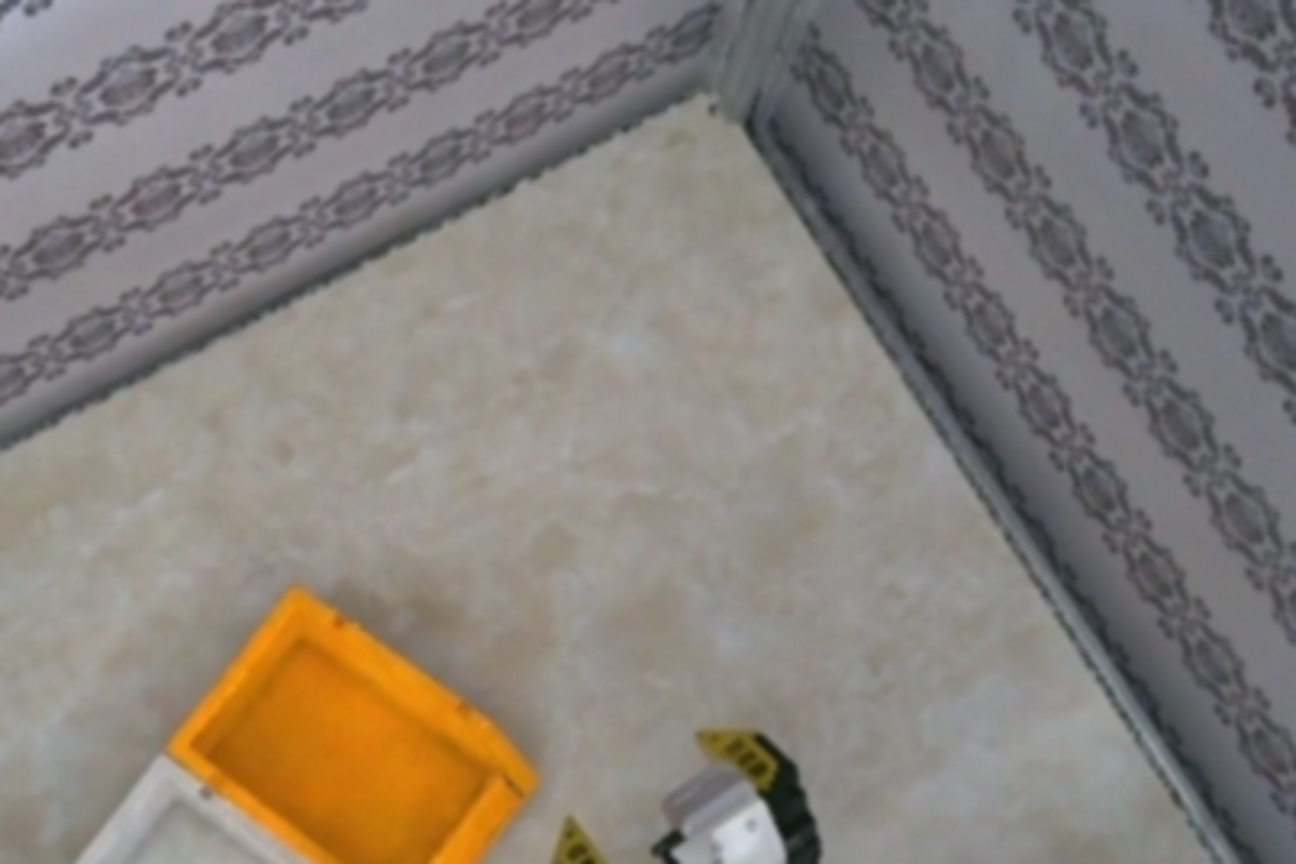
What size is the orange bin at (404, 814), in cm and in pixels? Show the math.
Real size ≈ 18.2 cm
Opposite edges: (234, 661), (480, 853)
Apparent size = √((480 - 234)² + (853 - 661)²) = 312 px
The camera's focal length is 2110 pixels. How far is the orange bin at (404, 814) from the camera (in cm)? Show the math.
Depth = focal length × real size / apparent size = 2110 × 18.2 / 312 = 123.1 cm
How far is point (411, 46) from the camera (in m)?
1.14
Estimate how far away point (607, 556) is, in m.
1.31
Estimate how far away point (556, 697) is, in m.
1.28
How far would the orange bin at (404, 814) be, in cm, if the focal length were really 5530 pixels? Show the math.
Depth = focal length × real size / apparent size = 5530 × 18.2 / 312 = 322.6 cm
